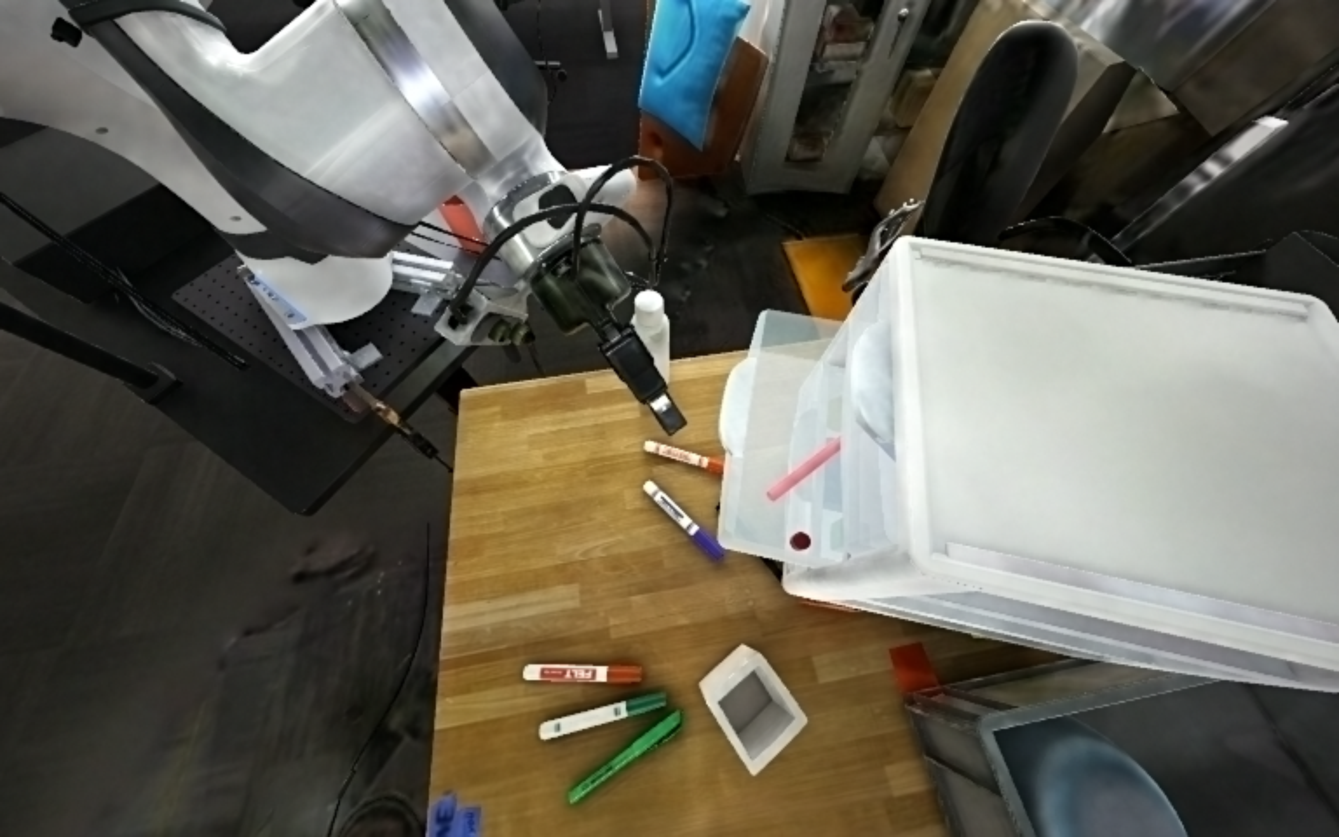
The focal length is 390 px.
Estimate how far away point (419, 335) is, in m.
0.634
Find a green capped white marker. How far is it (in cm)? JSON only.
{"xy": [611, 715], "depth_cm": 41.8}
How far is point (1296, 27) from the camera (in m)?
0.773
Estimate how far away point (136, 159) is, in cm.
37.9
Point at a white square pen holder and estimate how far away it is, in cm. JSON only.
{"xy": [750, 726], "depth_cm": 41.3}
